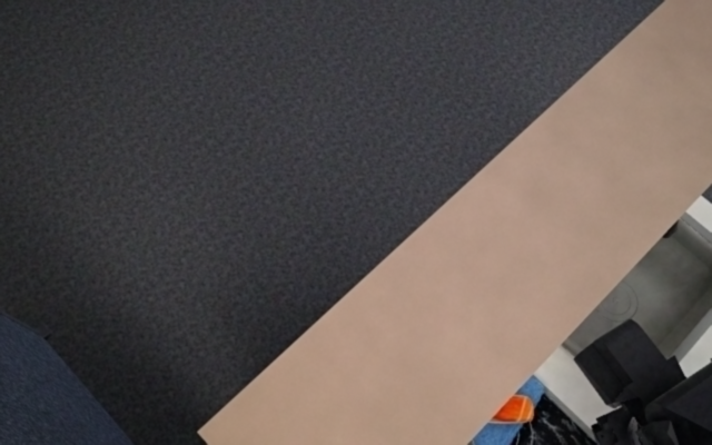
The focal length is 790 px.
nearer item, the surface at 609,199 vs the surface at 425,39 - the surface at 609,199
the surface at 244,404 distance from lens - 1.5 feet
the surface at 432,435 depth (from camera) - 1.5 feet
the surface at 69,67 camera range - 6.0 feet
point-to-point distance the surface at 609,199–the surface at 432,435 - 0.6 feet
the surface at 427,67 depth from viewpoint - 6.2 feet
